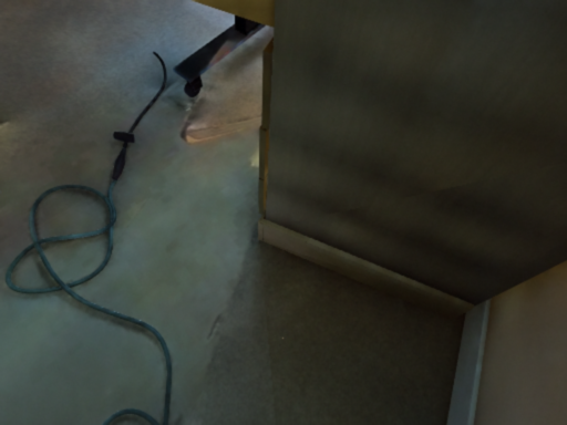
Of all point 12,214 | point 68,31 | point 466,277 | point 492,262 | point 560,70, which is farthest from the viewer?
point 68,31

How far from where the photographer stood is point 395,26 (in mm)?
394

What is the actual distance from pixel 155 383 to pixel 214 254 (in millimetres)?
326

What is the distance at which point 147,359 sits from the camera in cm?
83.5

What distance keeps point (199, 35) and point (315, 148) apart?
40.19 inches

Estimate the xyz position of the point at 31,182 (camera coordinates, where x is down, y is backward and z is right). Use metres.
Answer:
(-0.086, -1.036, -0.710)

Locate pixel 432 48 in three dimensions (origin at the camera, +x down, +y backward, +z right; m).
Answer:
(-0.178, -0.397, 0.161)

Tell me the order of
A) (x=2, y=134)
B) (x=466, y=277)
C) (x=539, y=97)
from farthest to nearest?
(x=2, y=134), (x=466, y=277), (x=539, y=97)

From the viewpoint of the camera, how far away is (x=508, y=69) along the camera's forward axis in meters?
0.383

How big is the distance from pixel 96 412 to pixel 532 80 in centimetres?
94.9

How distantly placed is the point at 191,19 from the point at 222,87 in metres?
0.393

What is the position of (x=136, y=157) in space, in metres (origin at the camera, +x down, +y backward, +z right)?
(-0.164, -1.099, -0.439)

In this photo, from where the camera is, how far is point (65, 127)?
1.135 meters

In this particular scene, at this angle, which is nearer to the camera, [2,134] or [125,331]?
[125,331]

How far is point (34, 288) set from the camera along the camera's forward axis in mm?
895

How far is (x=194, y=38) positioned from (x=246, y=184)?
2.232 ft

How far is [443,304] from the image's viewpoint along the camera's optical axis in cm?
86.9

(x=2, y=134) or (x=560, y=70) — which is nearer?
(x=560, y=70)

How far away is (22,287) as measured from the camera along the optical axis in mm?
894

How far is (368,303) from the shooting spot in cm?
92.9

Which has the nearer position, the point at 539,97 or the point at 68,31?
the point at 539,97

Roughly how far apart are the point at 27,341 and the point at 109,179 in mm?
453

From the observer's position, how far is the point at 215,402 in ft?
2.631
